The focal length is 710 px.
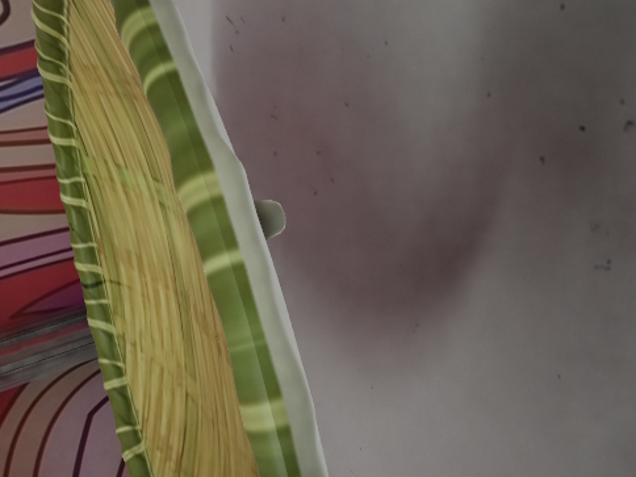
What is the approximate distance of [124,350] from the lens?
0.221 metres

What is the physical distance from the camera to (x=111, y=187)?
0.197 m

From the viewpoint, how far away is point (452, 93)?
21.4 centimetres

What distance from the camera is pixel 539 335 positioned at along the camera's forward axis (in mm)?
211

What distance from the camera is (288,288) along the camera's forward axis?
334 mm

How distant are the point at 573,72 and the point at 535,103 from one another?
0.014 meters

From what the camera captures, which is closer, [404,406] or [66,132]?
[66,132]

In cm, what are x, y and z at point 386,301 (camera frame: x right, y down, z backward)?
(2.6, 2.4, -27.1)

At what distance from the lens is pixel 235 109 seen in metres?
0.329

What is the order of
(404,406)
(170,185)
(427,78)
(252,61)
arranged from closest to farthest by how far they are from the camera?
(170,185) < (427,78) < (404,406) < (252,61)

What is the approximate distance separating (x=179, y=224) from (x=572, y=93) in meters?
0.104

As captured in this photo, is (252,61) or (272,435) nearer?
(272,435)

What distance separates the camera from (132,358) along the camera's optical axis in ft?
0.717

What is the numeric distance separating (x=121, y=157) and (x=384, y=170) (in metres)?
0.101

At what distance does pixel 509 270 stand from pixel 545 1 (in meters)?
0.078

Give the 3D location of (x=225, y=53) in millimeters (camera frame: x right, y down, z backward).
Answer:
(-42, -85, -323)

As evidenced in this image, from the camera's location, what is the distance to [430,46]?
0.217 meters
